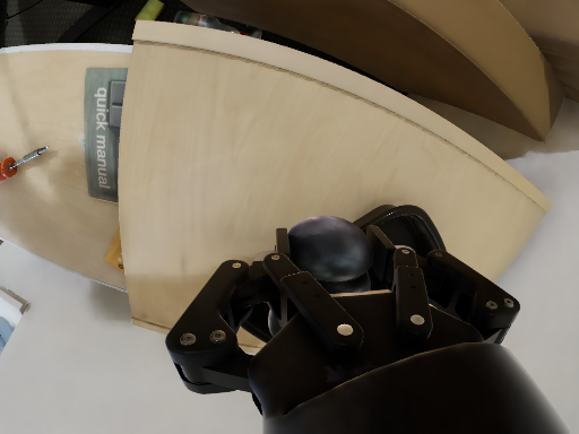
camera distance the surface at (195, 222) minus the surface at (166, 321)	-86 millimeters
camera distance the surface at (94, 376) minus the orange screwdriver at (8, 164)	86 millimeters
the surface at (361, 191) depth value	231 millimeters
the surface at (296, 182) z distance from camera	224 millimeters
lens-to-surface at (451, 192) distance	236 millimeters
